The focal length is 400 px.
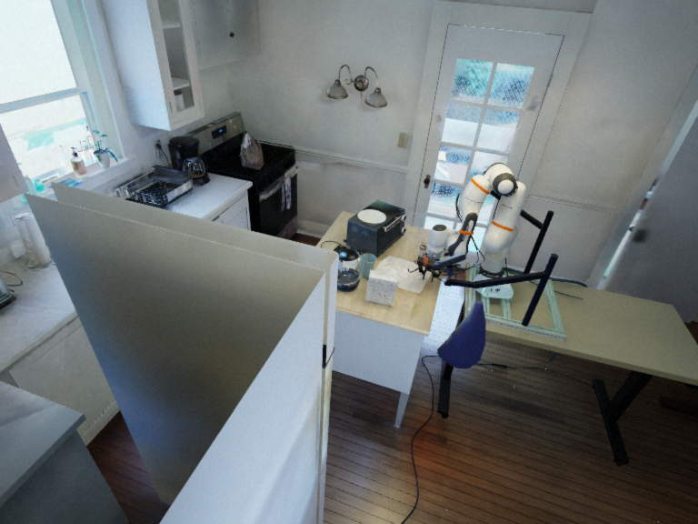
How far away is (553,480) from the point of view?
7.577 ft

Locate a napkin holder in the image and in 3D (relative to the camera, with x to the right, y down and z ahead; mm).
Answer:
[373,287], at (123, 132, 2046)

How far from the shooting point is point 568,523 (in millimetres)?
2127

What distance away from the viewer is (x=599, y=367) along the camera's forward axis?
119.61 inches

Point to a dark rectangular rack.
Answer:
[182, 177]

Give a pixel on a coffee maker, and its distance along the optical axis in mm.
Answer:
(191,150), 2955 mm

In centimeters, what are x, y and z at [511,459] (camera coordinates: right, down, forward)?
(97.0, 118.2, 239.5)

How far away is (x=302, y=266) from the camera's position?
88.3 centimetres

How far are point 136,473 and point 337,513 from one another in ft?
3.660

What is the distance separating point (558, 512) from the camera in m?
2.169

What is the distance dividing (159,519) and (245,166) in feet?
8.109

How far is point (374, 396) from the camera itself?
2.698 m

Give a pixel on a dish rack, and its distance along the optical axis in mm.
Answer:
[160, 198], 2865 mm

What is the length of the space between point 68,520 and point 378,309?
1539 millimetres

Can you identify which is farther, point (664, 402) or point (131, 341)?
point (664, 402)

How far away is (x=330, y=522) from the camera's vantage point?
2055 mm

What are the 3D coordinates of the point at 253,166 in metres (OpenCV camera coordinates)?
(-0.793, -0.785, 3.311)

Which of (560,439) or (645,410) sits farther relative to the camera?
(645,410)

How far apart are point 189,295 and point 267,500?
0.535 m

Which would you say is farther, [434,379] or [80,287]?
[434,379]

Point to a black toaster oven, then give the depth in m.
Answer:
(374,235), 2.340 m

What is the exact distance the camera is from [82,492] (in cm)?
158.3
